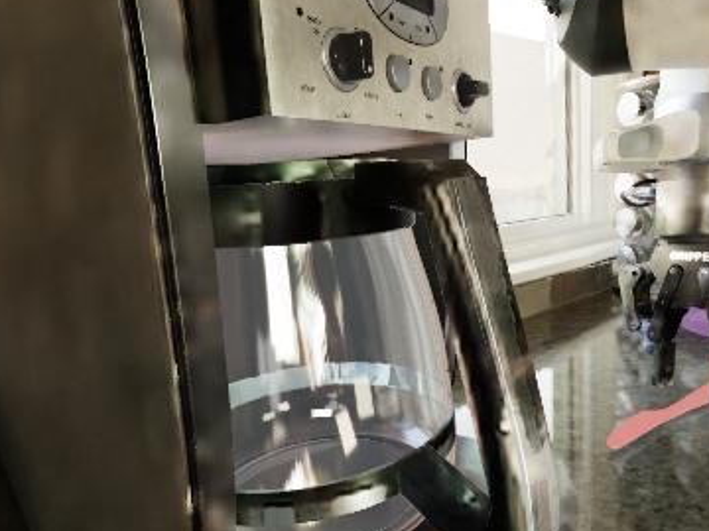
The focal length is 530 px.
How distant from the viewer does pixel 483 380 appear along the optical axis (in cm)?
17.9

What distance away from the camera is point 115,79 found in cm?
16.8

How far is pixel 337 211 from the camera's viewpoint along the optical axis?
0.717ft

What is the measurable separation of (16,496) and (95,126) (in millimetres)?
214

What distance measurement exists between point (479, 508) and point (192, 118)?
17.8cm

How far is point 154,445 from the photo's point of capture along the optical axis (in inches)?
7.60

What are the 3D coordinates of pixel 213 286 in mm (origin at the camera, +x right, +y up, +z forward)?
(-45, -8, 182)

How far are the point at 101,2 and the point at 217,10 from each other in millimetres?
31

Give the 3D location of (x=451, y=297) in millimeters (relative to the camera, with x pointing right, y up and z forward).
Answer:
(35, -12, 185)

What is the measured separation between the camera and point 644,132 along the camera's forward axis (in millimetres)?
383

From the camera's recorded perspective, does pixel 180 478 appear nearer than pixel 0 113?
Yes

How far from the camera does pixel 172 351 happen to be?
0.17 m

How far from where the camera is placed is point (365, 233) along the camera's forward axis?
226mm

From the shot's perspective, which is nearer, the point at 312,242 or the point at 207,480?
the point at 207,480

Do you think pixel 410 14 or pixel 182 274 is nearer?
pixel 182 274

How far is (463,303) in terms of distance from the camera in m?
0.18

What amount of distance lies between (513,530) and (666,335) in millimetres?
323
